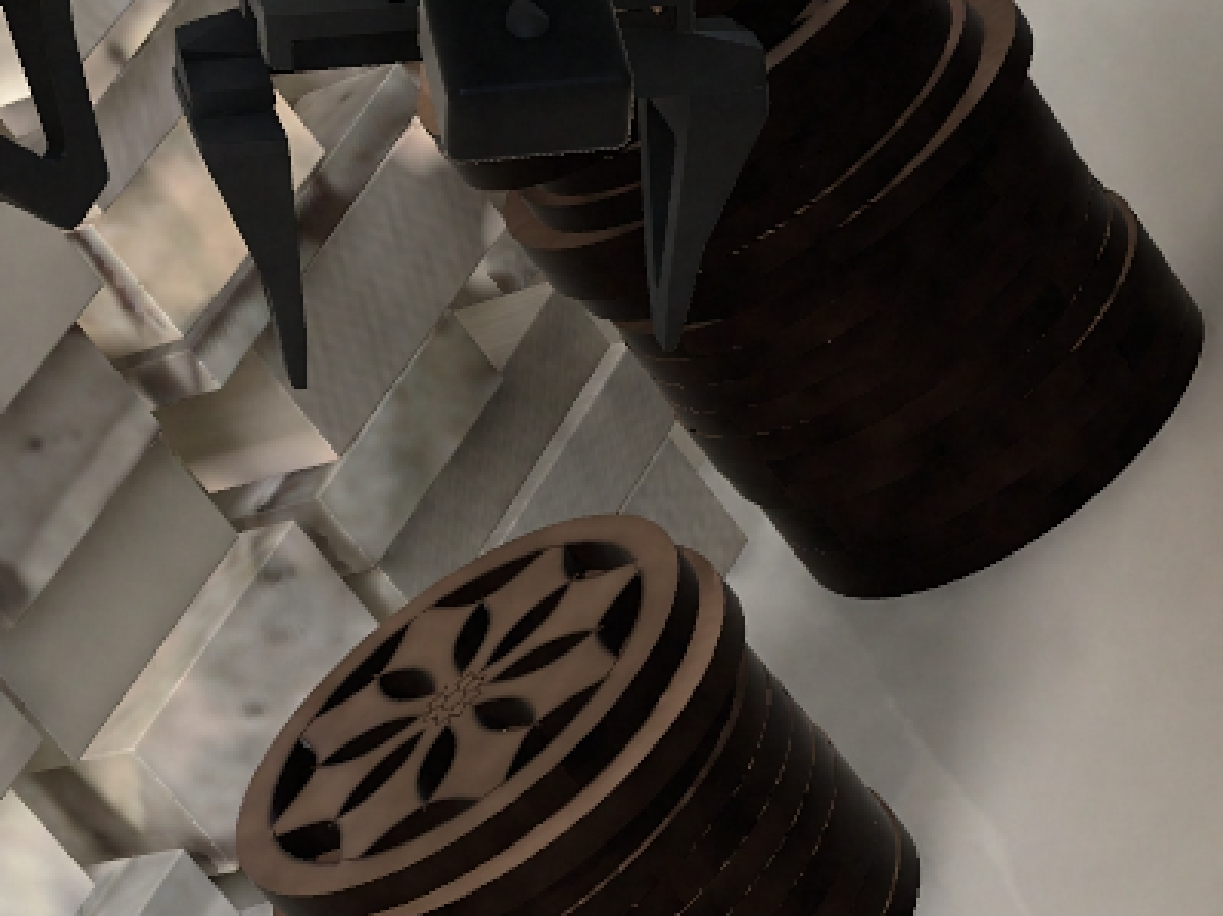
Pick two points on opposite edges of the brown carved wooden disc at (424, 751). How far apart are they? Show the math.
Physical span ≈ 13.4 cm
Edges: (257, 886), (680, 548)
Span in pixels = √((680 - 257)² + (886 - 548)²) = 541 px
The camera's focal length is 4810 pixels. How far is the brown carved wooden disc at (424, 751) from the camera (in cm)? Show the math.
Depth = focal length × physical span / span in pixels = 4810 × 13.4 / 541 = 119.1 cm
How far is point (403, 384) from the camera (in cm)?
133.6
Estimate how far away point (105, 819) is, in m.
1.278
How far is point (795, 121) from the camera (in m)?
1.258
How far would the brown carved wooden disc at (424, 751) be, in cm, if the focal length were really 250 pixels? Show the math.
Depth = focal length × physical span / span in pixels = 250 × 13.4 / 541 = 6.2 cm
